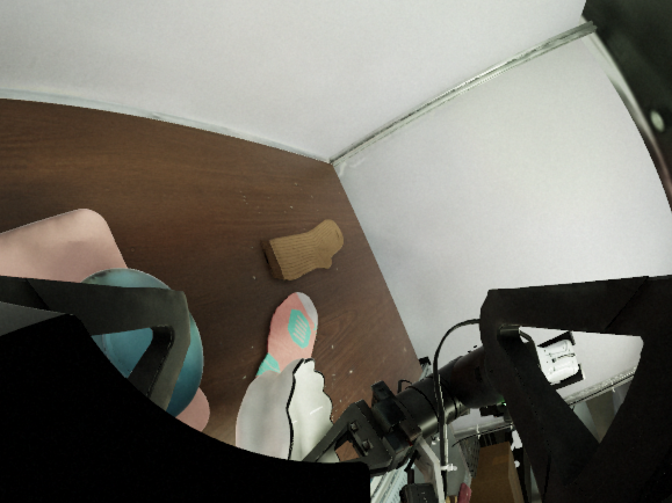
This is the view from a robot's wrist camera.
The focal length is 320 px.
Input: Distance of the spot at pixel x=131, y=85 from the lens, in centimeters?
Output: 36.3
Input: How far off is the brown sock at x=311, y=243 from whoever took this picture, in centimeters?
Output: 65.8
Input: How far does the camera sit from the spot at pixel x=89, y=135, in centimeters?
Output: 30.5
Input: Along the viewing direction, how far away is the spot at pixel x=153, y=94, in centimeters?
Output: 40.9
